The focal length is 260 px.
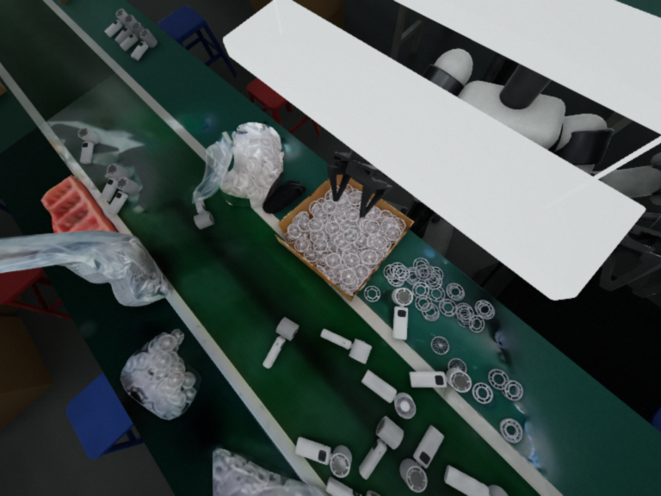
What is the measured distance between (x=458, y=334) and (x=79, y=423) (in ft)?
5.128

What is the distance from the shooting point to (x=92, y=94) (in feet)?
3.926

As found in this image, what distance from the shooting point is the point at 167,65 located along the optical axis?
1230 mm

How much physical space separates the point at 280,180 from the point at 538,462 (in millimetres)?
1154

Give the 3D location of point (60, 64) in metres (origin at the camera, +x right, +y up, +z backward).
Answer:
(-1.458, 0.991, -1.272)

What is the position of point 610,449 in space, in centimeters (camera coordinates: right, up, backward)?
(72.6, -52.8, -73.6)

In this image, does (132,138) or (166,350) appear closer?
(166,350)

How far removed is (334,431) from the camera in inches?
29.75

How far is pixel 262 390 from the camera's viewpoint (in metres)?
0.790

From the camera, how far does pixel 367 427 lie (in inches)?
29.85

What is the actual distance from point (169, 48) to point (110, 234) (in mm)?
1124

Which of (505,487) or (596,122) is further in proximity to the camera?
(505,487)

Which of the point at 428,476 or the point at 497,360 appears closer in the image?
the point at 428,476

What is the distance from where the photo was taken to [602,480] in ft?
2.349

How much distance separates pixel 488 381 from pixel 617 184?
578 mm

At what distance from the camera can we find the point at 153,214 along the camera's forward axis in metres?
0.985

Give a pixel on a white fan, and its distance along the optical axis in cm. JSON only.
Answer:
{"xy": [402, 295], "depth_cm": 80.7}

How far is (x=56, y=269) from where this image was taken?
3.029 ft
